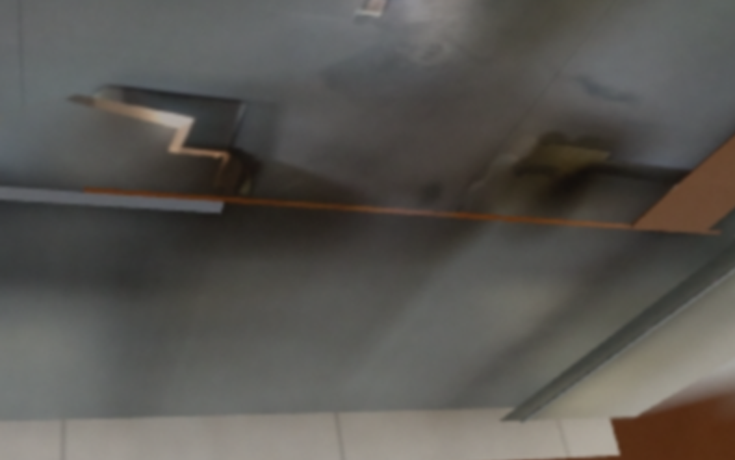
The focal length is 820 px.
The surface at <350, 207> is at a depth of 96.4 centimeters.
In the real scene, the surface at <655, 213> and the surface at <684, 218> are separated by 5.0 centimeters, point to point.
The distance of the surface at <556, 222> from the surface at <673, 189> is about 15.1 centimeters.
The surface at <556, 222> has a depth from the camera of 105.8 centimeters.
